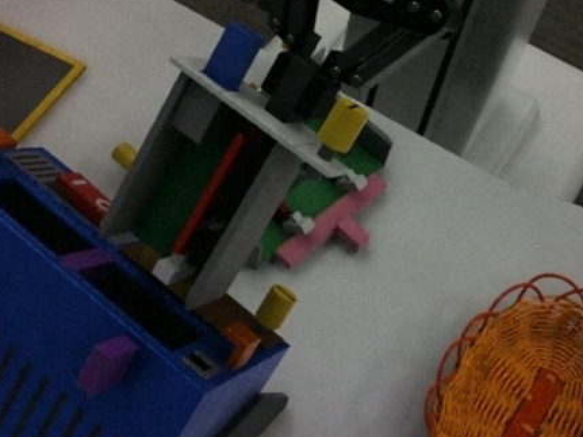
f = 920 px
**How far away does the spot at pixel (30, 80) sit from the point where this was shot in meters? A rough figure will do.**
0.68

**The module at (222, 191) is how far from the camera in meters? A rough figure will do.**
0.42

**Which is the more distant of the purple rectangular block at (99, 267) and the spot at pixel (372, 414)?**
spot at pixel (372, 414)

